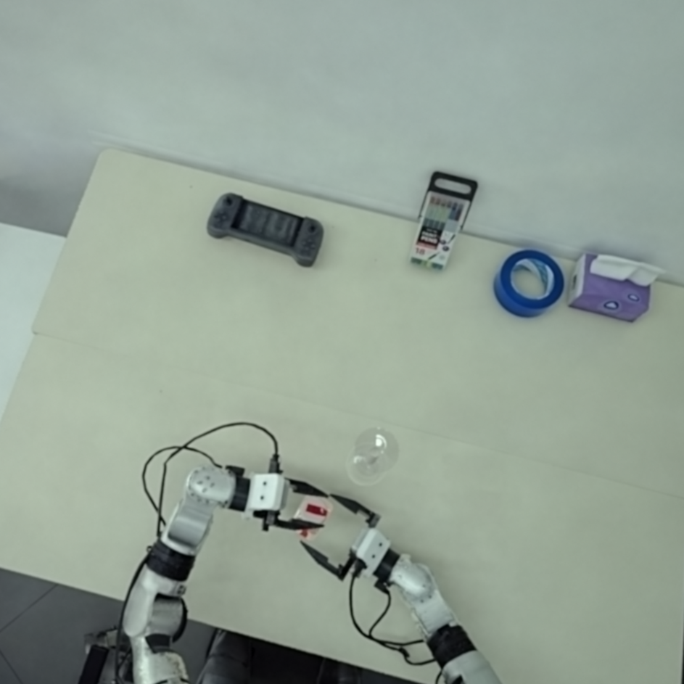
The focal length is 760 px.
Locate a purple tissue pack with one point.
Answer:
[632, 284]

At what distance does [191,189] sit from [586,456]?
34.80 inches

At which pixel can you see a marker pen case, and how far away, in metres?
[447, 209], 1.335 metres

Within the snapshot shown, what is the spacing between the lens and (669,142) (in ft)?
3.669

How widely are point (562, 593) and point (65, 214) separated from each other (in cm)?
139.9

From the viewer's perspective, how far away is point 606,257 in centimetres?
136.2

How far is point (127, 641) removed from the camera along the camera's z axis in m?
1.854

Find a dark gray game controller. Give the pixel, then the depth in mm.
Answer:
(254, 220), 1394 mm

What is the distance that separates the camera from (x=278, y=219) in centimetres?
139.8

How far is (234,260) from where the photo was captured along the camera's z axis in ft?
4.671

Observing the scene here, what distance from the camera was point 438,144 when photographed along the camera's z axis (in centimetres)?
124.4

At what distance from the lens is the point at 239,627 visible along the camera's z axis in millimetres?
1221

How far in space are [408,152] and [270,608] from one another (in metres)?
0.786

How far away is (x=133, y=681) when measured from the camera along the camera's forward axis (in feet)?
5.940

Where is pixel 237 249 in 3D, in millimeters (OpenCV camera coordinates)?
(-199, -177, 1431)

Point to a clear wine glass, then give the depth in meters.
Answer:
[365,461], 1.146 meters

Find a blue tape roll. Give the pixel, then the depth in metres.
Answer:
[553,286], 1.410 metres

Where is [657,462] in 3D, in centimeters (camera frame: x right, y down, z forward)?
(55.3, 21.1, 137.1)

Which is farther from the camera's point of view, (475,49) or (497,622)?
(497,622)

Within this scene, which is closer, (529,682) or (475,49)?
(475,49)

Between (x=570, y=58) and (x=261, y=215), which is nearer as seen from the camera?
(x=570, y=58)

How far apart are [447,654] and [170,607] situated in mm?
394
